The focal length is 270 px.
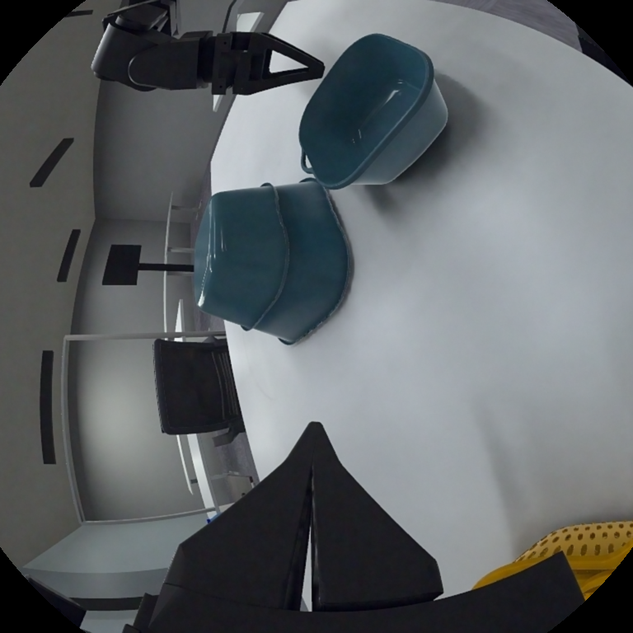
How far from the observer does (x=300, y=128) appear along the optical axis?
248mm

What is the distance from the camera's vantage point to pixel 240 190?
29.2 centimetres

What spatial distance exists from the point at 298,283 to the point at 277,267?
29 millimetres

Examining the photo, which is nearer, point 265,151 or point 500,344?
point 500,344

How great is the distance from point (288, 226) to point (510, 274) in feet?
0.72

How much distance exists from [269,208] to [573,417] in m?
0.34

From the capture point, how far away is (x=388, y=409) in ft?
0.79

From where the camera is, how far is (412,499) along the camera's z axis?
208 millimetres

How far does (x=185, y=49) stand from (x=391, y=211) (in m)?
0.26

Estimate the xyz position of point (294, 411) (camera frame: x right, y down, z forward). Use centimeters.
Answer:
(-3.3, 14.5, 39.2)

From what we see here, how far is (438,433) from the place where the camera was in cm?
19.4

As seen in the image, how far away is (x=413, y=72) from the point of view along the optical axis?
0.537 ft

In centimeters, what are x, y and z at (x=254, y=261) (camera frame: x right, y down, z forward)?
(-6.2, -5.5, 26.0)

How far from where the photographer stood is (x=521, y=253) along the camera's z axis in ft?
0.46

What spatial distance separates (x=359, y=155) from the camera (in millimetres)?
259

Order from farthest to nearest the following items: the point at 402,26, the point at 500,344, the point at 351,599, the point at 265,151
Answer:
the point at 265,151 → the point at 402,26 → the point at 500,344 → the point at 351,599

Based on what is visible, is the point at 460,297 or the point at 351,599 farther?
the point at 460,297
